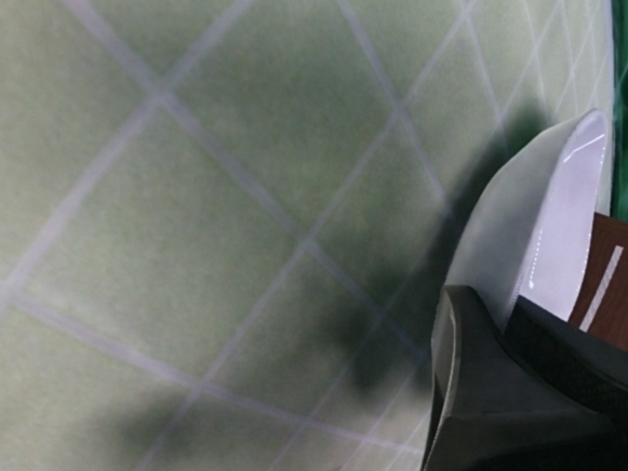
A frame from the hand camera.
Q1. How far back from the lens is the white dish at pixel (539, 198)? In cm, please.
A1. About 10.4 cm

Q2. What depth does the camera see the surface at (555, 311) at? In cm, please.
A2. About 20.5 cm

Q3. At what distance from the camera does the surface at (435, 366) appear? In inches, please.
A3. About 4.5 in

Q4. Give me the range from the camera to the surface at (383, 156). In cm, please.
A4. About 10.7 cm

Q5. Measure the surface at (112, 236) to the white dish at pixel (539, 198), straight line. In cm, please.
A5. About 9.6 cm

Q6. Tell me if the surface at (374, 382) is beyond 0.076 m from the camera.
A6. Yes

